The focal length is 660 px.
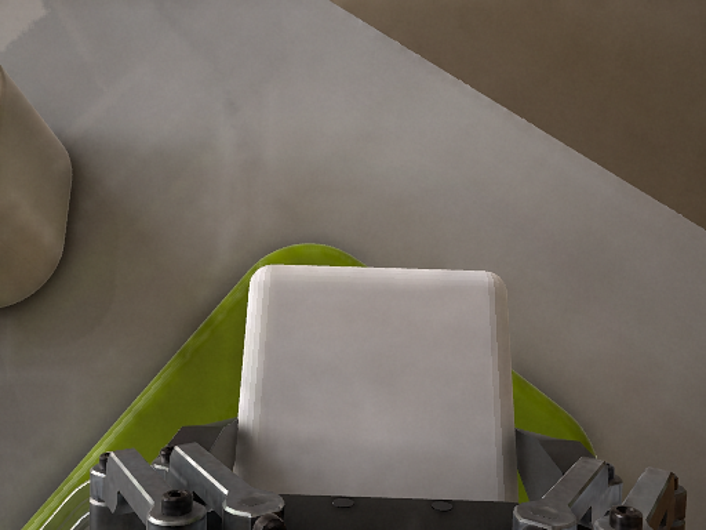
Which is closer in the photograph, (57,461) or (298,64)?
(57,461)

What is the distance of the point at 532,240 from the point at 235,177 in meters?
0.192

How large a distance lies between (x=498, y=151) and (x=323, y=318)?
25.7cm

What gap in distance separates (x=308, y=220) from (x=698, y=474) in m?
0.267

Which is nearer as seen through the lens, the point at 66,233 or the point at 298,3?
the point at 66,233

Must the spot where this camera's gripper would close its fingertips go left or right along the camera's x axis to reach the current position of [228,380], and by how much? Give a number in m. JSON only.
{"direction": "left", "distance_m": 0.073}

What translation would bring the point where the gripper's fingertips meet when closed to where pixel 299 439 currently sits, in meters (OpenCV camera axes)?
(-0.024, -0.001, -0.025)

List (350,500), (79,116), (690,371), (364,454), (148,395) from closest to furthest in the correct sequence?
(350,500) → (364,454) → (148,395) → (690,371) → (79,116)

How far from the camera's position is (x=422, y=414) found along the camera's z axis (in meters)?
0.209

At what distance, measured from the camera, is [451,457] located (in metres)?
0.204

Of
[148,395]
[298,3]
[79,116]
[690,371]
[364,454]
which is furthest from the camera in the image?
[298,3]

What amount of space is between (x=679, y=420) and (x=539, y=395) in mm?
91

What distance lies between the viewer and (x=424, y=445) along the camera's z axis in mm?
206

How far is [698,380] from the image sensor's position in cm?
38.5

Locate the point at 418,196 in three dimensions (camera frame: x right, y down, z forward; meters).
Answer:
(0.042, -0.043, 0.422)

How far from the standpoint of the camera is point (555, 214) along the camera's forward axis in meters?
0.420

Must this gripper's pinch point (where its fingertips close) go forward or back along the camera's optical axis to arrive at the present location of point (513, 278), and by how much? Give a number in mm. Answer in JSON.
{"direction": "forward", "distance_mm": 174}

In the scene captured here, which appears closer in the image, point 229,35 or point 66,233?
point 66,233

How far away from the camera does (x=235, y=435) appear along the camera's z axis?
0.676ft

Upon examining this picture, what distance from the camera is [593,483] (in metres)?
0.137

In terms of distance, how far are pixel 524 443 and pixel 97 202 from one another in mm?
318

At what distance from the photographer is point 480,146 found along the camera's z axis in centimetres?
43.6

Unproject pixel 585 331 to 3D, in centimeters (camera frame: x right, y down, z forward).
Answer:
(13.8, 4.0, 39.4)

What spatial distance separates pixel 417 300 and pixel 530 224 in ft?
0.716

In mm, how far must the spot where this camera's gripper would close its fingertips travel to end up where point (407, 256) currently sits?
190

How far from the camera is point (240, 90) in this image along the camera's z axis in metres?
0.447

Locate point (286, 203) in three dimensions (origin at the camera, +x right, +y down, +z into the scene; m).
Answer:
(-0.042, -0.039, 0.419)
